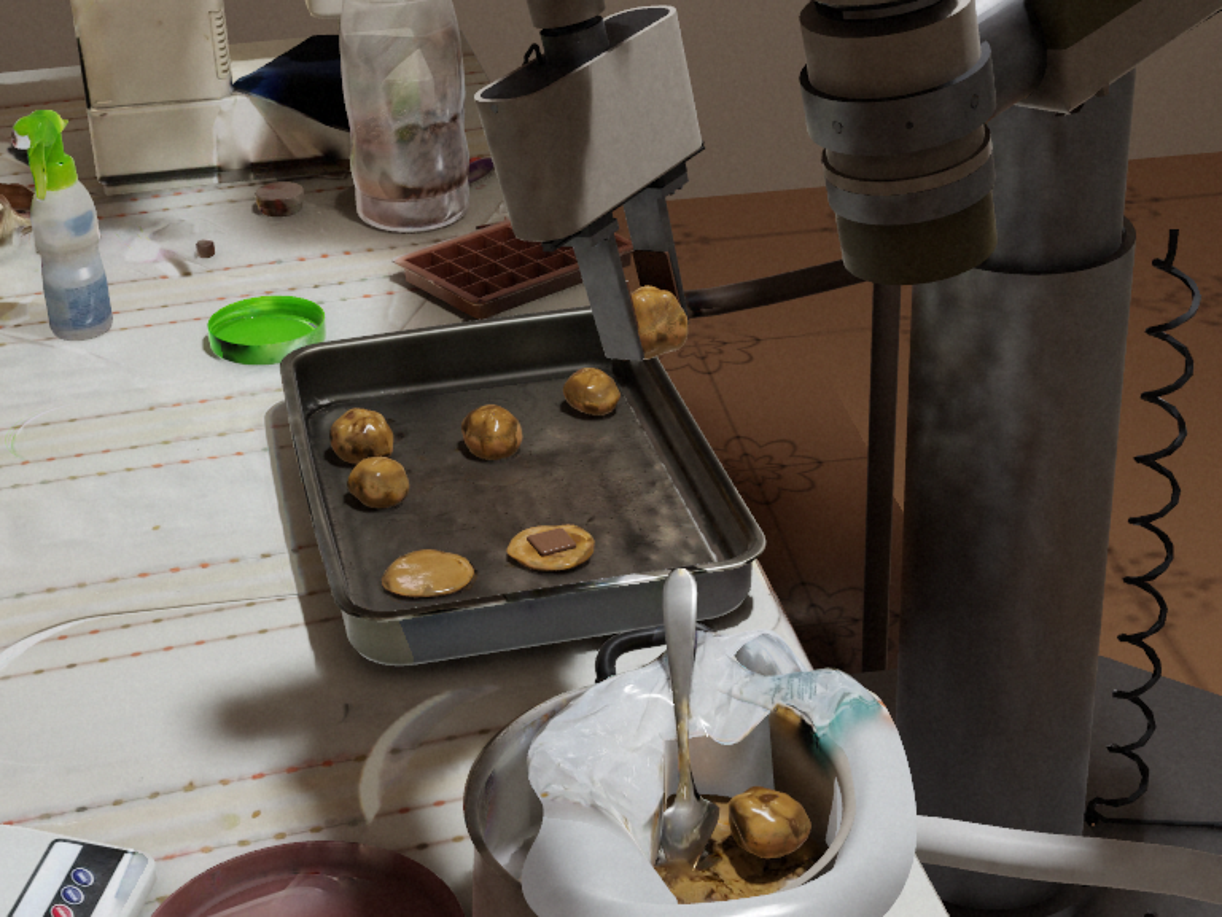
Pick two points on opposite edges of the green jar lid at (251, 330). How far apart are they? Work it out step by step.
Physical size ≈ 10.5 cm
Edges: (208, 330), (326, 330)
Size in the image = 326 − 208 = 118 px
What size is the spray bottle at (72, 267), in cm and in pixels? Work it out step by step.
Physical size ≈ 13.6 cm
Edges: (59, 191), (85, 340)
Size in the image = √((85 − 59)² + (340 − 191)²) = 151 px
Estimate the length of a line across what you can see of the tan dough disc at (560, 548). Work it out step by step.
Physical size ≈ 6.1 cm
Edges: (507, 548), (593, 548)
Size in the image = 593 − 507 = 86 px
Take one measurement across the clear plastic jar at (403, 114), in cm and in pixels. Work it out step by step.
Physical size ≈ 10.9 cm
Edges: (348, 118), (464, 110)
Size in the image = √((464 − 348)² + (118 − 110)²) = 116 px
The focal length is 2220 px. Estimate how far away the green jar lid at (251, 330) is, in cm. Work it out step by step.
Distance = focal length × physical size / size in the image = 2220 × 10.5 / 118 = 197.5 cm
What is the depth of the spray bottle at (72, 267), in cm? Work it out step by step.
Distance = focal length × physical size / size in the image = 2220 × 13.6 / 151 = 199.9 cm
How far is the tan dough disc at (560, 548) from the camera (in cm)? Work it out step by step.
Distance = focal length × physical size / size in the image = 2220 × 6.1 / 86 = 157.5 cm
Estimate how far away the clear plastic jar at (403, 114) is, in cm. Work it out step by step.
Distance = focal length × physical size / size in the image = 2220 × 10.9 / 116 = 208.6 cm
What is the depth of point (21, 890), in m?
1.249
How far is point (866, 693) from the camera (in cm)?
125.8
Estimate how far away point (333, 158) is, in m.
2.253
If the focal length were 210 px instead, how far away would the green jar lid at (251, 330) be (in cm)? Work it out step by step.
Distance = focal length × physical size / size in the image = 210 × 10.5 / 118 = 18.7 cm
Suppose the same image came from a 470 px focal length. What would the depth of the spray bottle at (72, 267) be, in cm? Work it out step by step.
Distance = focal length × physical size / size in the image = 470 × 13.6 / 151 = 42.3 cm
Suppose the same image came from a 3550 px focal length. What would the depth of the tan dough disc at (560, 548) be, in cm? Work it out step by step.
Distance = focal length × physical size / size in the image = 3550 × 6.1 / 86 = 251.8 cm
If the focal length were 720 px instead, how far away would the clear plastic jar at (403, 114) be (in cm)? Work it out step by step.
Distance = focal length × physical size / size in the image = 720 × 10.9 / 116 = 67.7 cm
